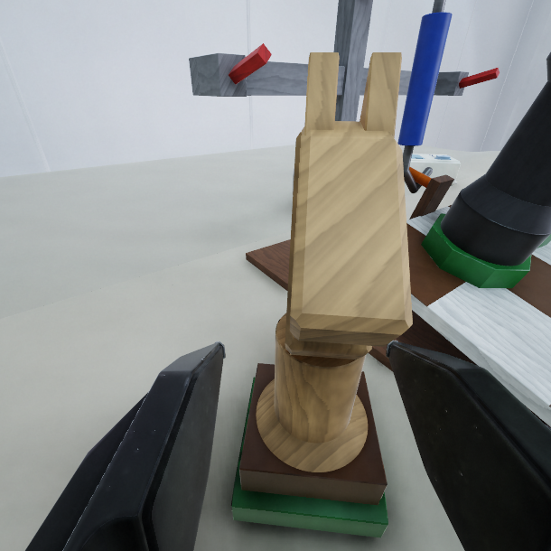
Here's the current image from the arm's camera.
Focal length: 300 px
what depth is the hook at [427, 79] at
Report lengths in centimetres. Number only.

14.9

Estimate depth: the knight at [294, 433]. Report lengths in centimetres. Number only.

8.5

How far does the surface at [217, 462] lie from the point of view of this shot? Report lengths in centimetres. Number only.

10.8

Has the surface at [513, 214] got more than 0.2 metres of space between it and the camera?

no

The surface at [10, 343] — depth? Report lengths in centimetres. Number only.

15.5

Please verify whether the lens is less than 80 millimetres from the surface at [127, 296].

no

